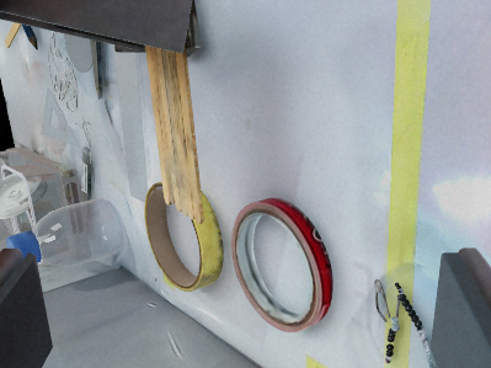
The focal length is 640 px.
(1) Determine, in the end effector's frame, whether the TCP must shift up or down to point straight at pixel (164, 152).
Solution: down
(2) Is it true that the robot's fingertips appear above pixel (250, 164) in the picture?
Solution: no
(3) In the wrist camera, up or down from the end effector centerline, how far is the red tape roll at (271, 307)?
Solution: down by 15.9 cm
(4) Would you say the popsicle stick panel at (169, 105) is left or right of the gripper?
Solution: left
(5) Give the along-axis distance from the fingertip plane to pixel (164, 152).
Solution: 20.8 cm
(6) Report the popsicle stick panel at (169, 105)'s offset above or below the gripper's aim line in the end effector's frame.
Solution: down by 1.2 cm
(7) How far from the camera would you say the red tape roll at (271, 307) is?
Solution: 41.4 cm
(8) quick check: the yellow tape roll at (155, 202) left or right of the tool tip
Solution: left
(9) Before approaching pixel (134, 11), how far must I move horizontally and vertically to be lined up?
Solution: left by 5.0 cm, up by 3.4 cm
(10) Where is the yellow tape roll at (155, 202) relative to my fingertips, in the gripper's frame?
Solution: left by 9.2 cm, down by 13.0 cm, forward by 35.5 cm
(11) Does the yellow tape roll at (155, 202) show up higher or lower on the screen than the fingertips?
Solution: higher
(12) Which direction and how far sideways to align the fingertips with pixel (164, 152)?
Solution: left by 5.3 cm
